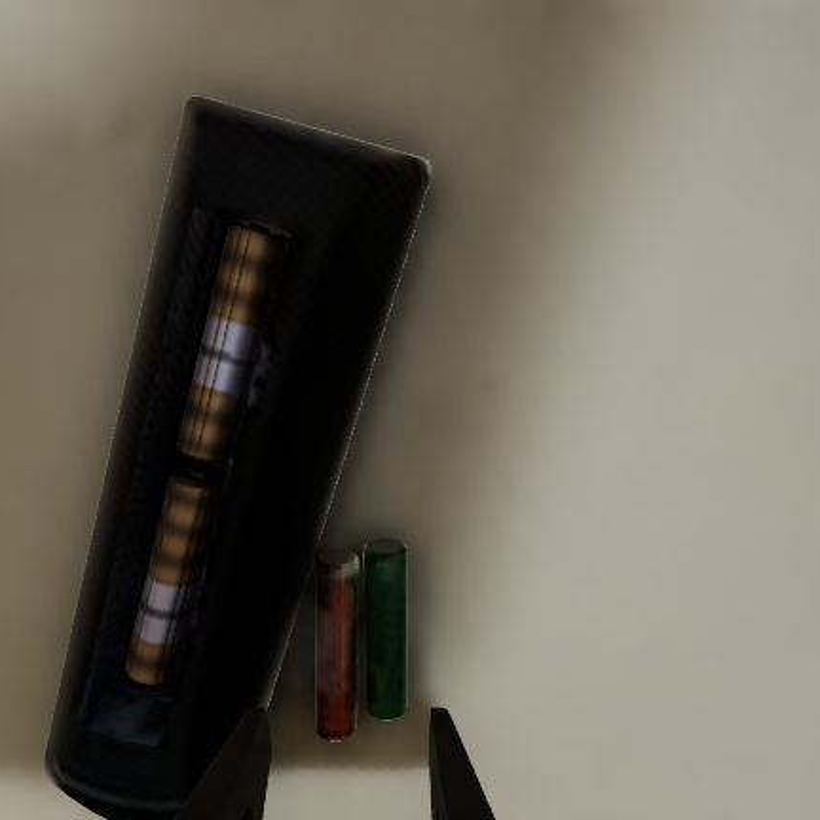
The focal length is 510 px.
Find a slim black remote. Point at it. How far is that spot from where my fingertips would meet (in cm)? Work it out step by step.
Where the fingertips would meet: pixel (349, 726), depth: about 10.3 cm
Slim black remote: pixel (236, 298), depth: about 10.0 cm
Forward = object depth - fingertip depth = 10.0 - 10.3 = -0.3 cm
Right of the fingertips: about -2.2 cm
Down from the fingertips: about -8.6 cm
Total distance = sqrt(forward^2 + right^2 + down^2) = sqrt((-0.3)^2 + (-2.2)^2 + (-8.6)^2) = 8.9 cm
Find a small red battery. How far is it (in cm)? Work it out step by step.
Position in the image: (335, 623)
Edge pixels: (336, 549), (336, 742)
Size in pixels = 742 - 549 = 193 px
True size: about 4.6 cm
Depth = focal length * true size / size in pixels = 510 * 4.6 / 193 = 12.2 cm
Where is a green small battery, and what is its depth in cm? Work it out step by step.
Position in the image: (390, 629)
Edge pixels: (385, 537), (385, 720)
Size in pixels = 720 - 537 = 183 px
True size: about 4.3 cm
Depth = focal length * true size / size in pixels = 510 * 4.3 / 183 = 12.0 cm
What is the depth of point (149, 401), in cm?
10.2
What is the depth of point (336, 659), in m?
0.119
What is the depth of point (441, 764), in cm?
8.5
